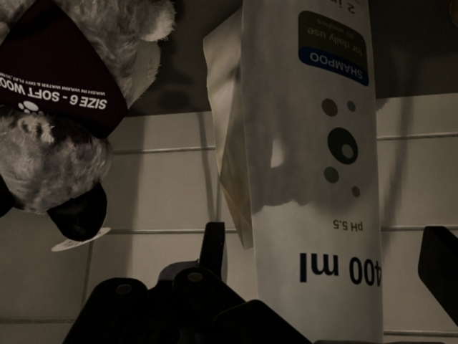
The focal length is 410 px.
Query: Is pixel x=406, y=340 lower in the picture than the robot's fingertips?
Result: Yes
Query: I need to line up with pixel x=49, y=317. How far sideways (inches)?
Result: Left: 6.6 inches
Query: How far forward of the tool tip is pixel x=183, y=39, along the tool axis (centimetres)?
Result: About 14.1 centimetres
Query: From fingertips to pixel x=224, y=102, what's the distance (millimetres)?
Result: About 103 millimetres
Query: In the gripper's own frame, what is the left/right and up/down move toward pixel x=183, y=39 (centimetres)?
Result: Left: 6.9 centimetres; up: 7.6 centimetres
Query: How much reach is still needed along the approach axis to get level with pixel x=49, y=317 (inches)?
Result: About 3.9 inches
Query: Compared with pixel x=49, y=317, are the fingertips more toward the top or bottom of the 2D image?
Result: Top
